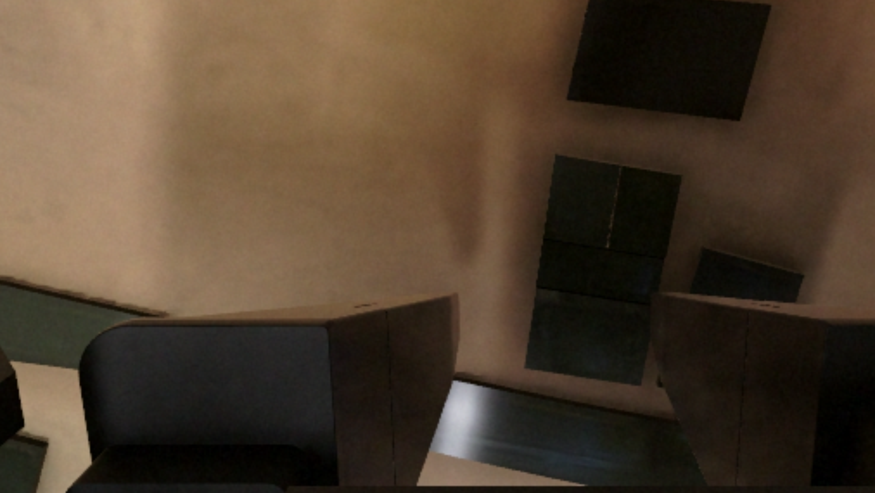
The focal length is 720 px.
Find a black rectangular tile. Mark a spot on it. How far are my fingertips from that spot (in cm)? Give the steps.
Where the fingertips would meet: at (554, 309), depth ≈ 15.5 cm
Black rectangular tile: at (678, 35), depth ≈ 15.7 cm
Ahead = object depth - fingertip depth = 15.7 - 15.5 = 0.2 cm
Right of the fingertips ≈ 2.7 cm
Down from the fingertips ≈ -5.9 cm
Straight-line distance = √(ahead² + right² + down²) = √(0.2² + 2.7² + (-5.9)²) = 6.5 cm
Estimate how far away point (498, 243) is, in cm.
17.0
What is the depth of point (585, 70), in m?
0.159
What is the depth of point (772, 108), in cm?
16.3
